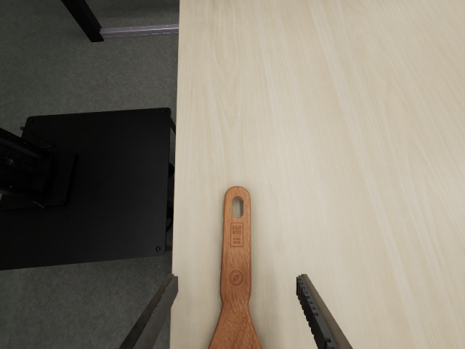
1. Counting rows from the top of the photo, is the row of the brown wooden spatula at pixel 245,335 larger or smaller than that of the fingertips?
The row number is larger for the brown wooden spatula at pixel 245,335.
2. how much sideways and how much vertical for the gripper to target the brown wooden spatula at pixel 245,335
Correction is 6 millimetres right and 51 millimetres down.
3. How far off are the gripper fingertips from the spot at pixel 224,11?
345 millimetres.
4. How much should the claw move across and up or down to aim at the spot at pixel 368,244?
Adjust 118 millimetres right and 4 millimetres up.
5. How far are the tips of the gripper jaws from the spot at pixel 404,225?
Around 167 millimetres to the spot at pixel 404,225.
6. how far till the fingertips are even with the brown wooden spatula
The brown wooden spatula: 13 millimetres.
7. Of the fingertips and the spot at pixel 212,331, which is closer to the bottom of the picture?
The spot at pixel 212,331 is nearer the bottom of the picture than the fingertips.
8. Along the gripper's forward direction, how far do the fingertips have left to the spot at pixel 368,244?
48 millimetres or so.
